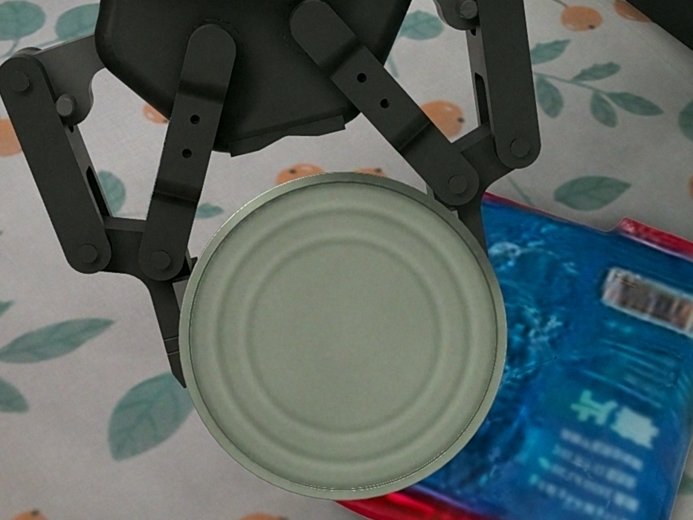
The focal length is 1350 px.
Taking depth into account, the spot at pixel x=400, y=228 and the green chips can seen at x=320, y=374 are 34 mm apart.
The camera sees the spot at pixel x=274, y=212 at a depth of 271 mm.
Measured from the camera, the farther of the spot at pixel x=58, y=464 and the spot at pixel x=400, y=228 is the spot at pixel x=58, y=464.
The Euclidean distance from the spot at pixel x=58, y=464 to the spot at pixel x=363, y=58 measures 244 mm.
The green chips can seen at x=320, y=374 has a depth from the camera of 272 mm.
